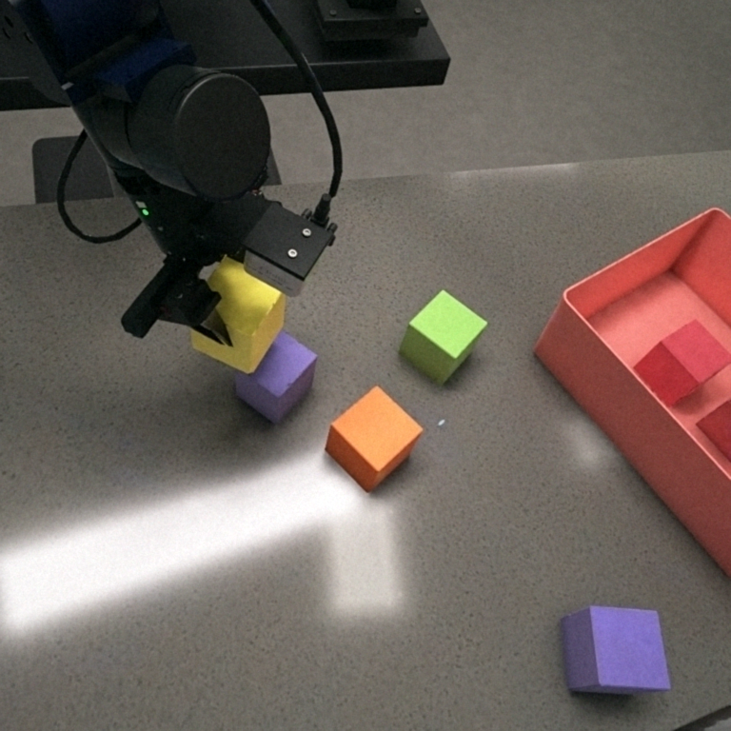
Give me the range from the camera to the purple block at column 588, row 637. -> roughly 498 millimeters
Distance of the orange block at column 380, row 427 from the lens? -> roughly 550 millimeters
In this photo, does the green block at column 436, row 358 lie less than 900 millimeters from the point the shot was taken from? -> yes
Where along the depth axis is the red block at column 672, row 369, counting from the camera? -> roughly 645 millimeters
How far into the scene is the spot at pixel column 530, row 630, counting from the camera? -> roughly 542 millimeters
The spot at pixel column 36, row 192 — depth? -> roughly 1337 millimeters
Please verify whether the lens is less than 600 millimeters from the spot at pixel column 234, row 93. -> yes
